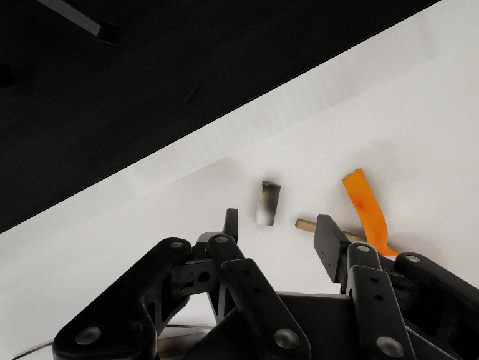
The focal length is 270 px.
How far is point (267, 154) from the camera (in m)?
0.21
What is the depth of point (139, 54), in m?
0.88
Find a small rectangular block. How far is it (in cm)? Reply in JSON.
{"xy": [270, 205], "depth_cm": 20.9}
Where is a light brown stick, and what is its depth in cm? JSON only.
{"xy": [309, 227], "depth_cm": 21.8}
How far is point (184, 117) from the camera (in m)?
0.93
